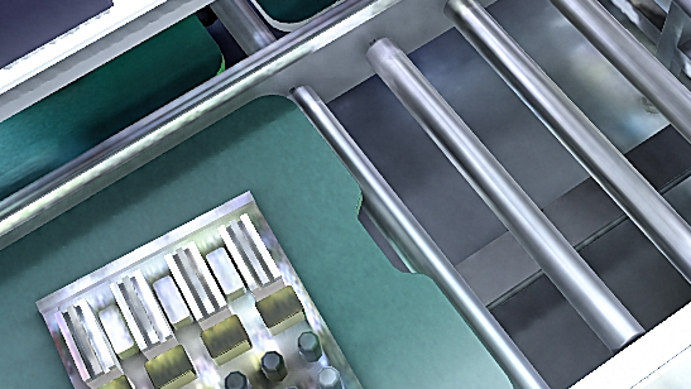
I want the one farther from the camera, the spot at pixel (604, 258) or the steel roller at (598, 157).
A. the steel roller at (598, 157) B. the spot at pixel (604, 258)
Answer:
B.
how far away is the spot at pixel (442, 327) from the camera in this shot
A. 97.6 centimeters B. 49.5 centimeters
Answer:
A.
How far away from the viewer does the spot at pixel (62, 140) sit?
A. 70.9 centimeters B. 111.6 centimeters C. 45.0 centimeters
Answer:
B.
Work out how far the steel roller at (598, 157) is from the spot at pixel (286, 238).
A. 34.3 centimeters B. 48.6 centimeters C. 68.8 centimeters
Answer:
A.
